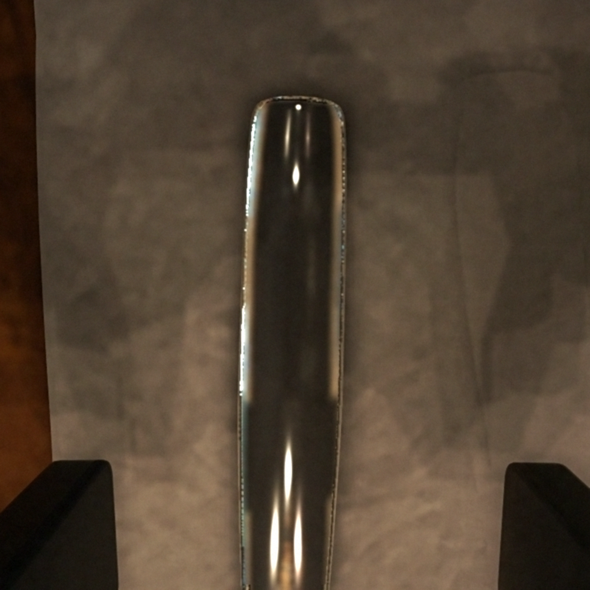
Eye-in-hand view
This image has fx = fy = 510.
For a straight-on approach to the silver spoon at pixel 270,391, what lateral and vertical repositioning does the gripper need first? 0.2 inches to the left, 0.6 inches up.
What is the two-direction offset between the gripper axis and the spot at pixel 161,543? 1.0 inches to the left, 0.6 inches down.
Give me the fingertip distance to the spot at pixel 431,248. Approx. 1.8 inches.
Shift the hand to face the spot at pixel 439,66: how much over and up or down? 0.8 inches to the right, 2.5 inches up.
